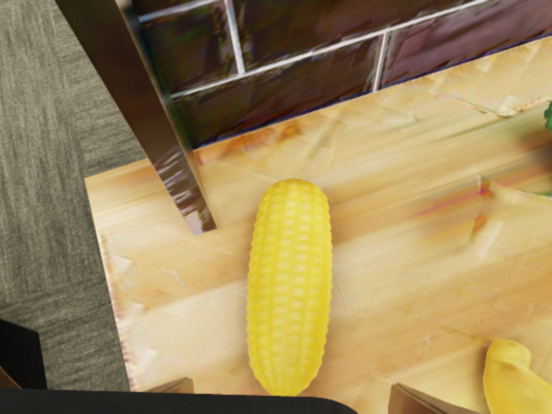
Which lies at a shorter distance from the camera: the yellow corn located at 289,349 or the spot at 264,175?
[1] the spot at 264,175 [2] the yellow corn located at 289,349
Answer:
2
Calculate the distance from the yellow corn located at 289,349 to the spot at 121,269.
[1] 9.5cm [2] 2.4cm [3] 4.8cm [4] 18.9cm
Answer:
1
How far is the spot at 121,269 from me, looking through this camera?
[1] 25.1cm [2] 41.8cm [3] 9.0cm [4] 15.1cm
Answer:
1
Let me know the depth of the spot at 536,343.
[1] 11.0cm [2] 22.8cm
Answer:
2
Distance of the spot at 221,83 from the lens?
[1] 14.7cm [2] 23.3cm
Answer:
2
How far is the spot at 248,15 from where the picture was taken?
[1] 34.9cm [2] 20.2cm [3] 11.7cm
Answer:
2
